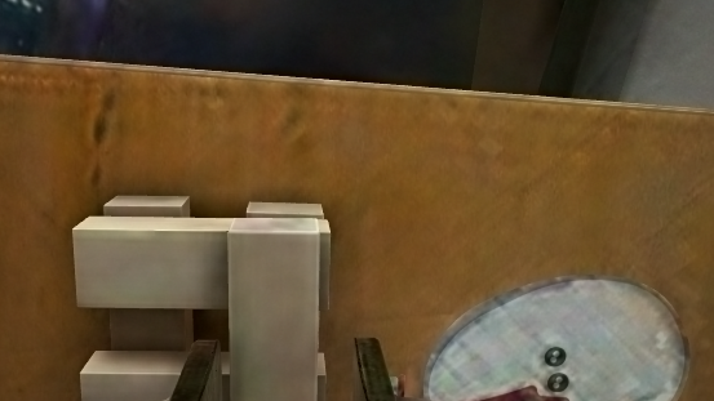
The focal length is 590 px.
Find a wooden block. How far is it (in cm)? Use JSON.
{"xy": [287, 326], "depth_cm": 16.0}
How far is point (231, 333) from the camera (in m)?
0.161
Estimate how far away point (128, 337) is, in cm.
19.3
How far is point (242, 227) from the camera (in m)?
0.158
